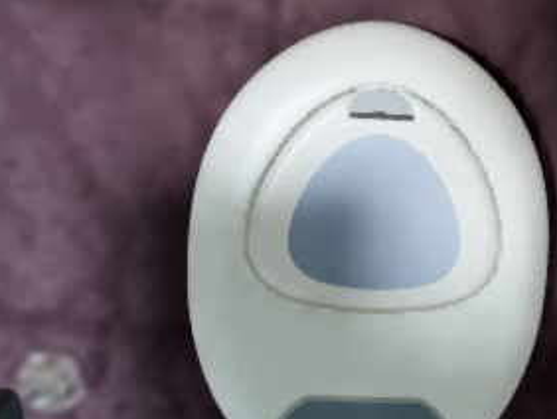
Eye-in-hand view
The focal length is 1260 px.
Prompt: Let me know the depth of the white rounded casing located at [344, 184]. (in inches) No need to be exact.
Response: 7 inches.

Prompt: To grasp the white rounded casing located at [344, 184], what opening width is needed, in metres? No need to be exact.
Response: 0.03 metres.

